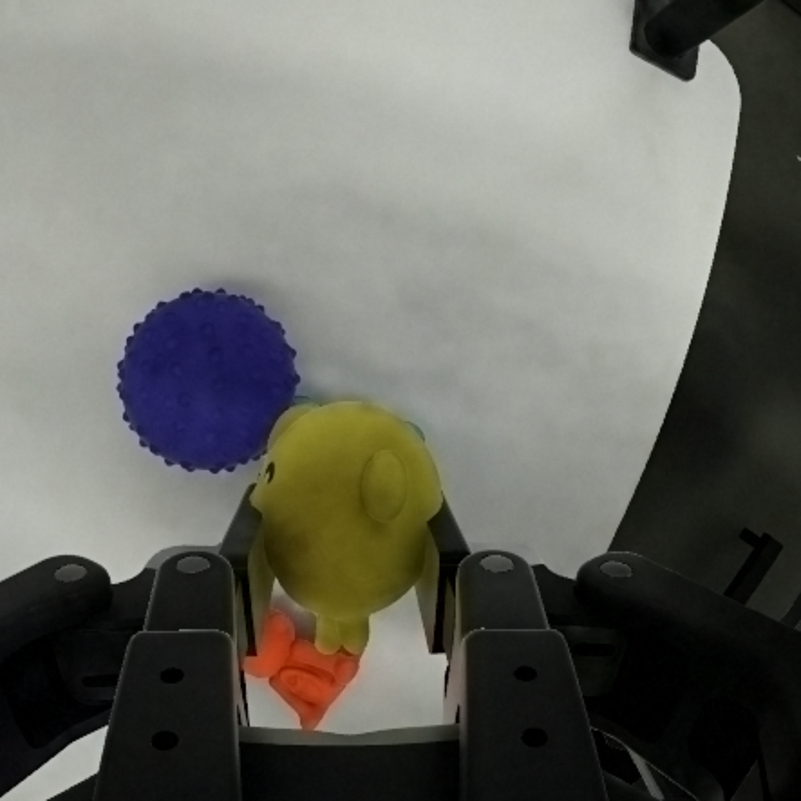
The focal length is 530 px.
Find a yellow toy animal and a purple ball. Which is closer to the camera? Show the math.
Yellow toy animal: pixel (335, 528), depth ≈ 8.9 cm
Purple ball: pixel (203, 384), depth ≈ 20.0 cm
Compare the depths: 8.9 < 20.0
Closer: yellow toy animal
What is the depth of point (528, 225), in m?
0.266
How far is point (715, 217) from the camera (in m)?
0.260
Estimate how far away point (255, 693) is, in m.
0.319
